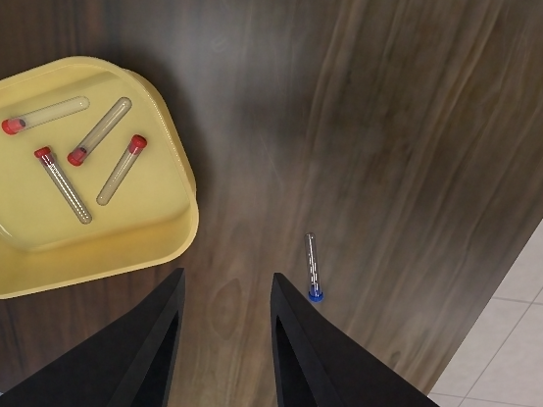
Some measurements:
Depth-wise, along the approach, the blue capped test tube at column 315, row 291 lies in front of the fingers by 16.0 cm.
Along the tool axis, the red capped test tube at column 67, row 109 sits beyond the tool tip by 17.5 cm.
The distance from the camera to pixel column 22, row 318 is 39.3 cm.
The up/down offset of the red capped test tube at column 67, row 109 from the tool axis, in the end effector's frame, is 2.7 cm up.
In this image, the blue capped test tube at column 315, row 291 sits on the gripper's right.
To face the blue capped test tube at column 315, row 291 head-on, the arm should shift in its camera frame down.
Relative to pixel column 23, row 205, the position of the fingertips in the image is lower.
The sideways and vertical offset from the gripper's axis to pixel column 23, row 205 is 21.3 cm left and 7.2 cm down.
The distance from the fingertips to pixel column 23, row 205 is 29.2 cm.
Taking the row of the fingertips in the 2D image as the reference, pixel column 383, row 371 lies below it.
